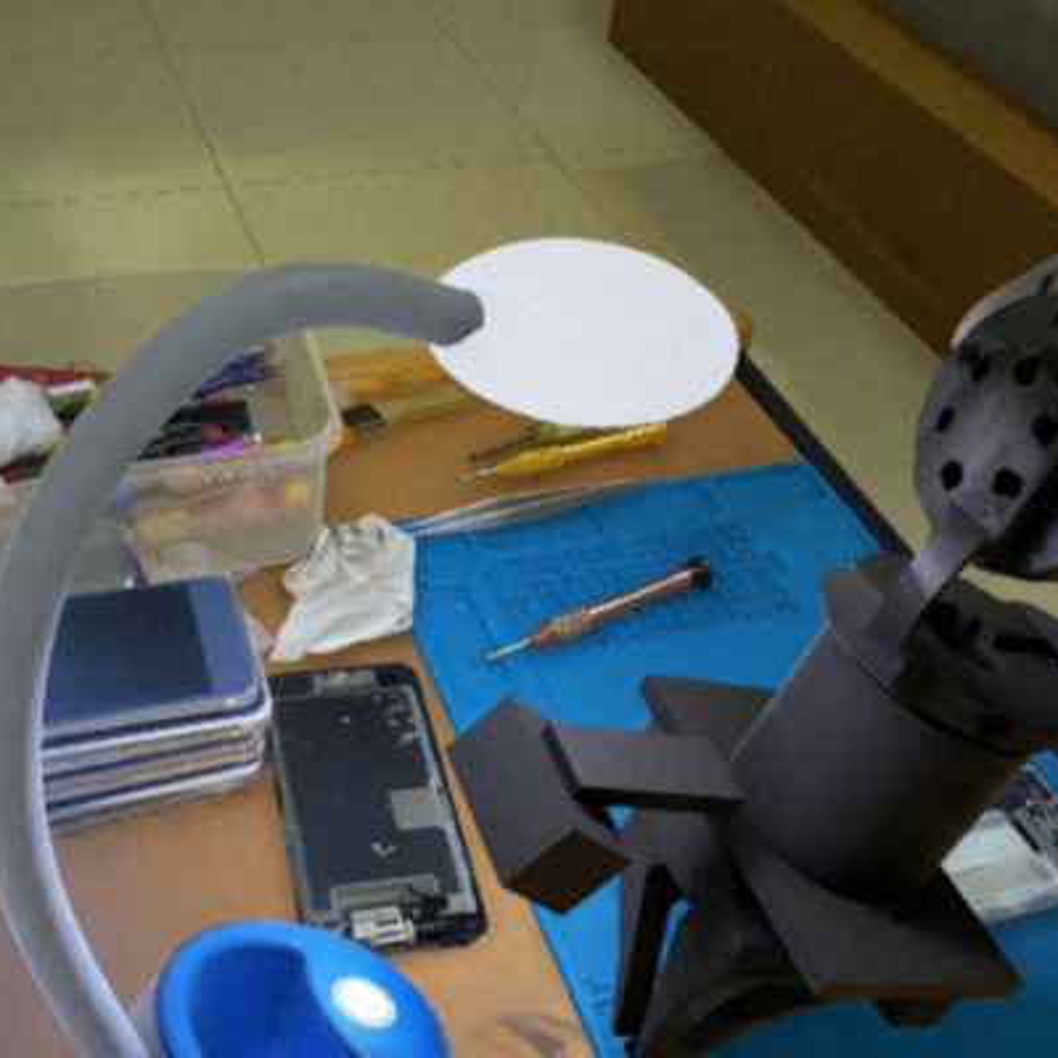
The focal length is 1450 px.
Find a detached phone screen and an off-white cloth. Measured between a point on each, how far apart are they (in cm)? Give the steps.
Detached phone screen: pixel (350, 736), depth ≈ 56.1 cm
Off-white cloth: pixel (355, 580), depth ≈ 62.3 cm
Offset in the image plane ≈ 5.8 cm
Depth offset = 62.3 - 56.1 = 6.2 cm
Total distance = √(offset in the image plane² + depth offset²) = √(5.8² + 6.2²) = 8.5 cm
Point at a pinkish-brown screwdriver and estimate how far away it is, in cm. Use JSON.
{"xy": [612, 607], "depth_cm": 61.5}
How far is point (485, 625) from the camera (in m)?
0.615
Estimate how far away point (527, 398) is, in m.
0.272
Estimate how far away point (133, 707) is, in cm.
50.0
